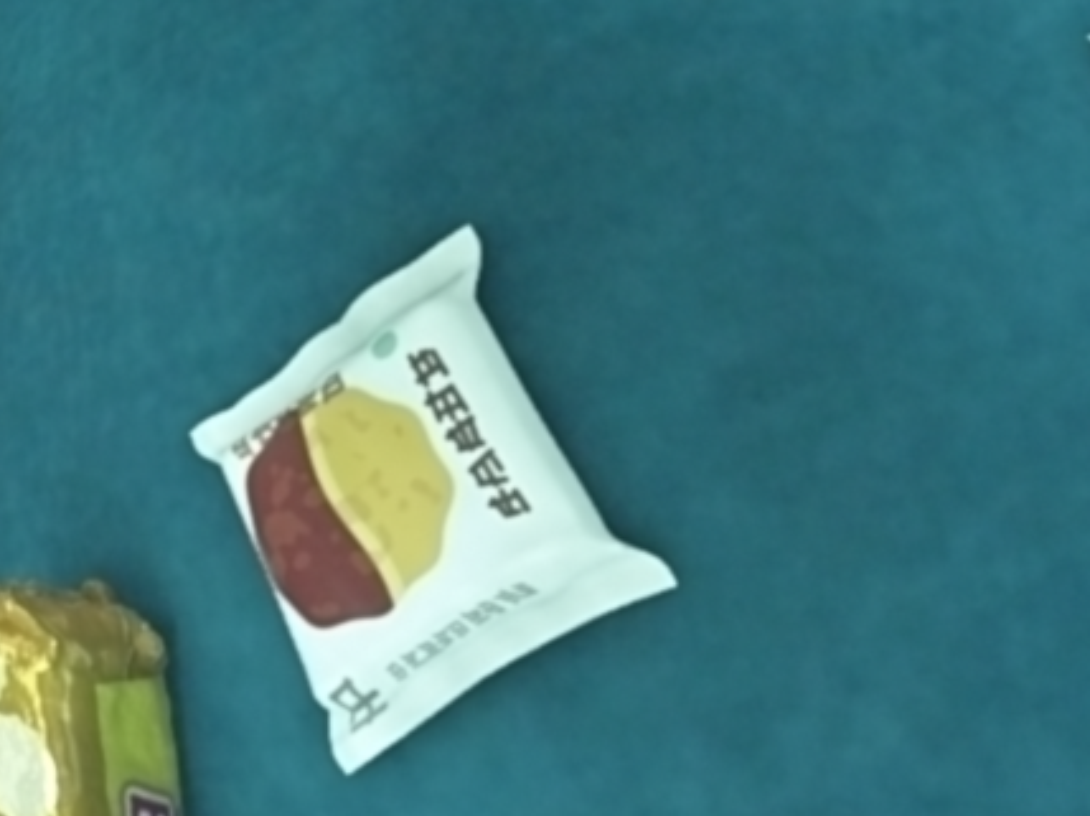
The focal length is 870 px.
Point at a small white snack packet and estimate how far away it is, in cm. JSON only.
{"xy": [392, 415], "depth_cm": 18.9}
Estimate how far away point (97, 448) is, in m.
0.24
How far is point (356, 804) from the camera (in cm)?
20.3
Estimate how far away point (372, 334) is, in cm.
20.6
